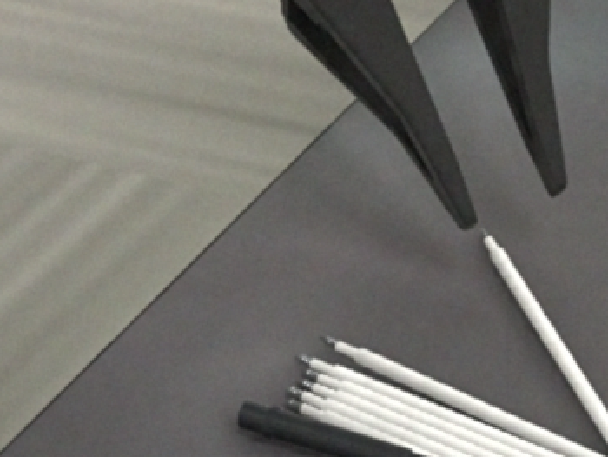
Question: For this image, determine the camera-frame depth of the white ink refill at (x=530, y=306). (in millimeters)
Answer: 566 millimetres

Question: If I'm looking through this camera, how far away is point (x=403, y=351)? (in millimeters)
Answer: 561 millimetres

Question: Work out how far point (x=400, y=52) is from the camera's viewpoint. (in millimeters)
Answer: 549 millimetres

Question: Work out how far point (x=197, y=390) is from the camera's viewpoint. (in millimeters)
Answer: 553 millimetres

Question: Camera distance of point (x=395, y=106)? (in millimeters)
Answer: 555 millimetres

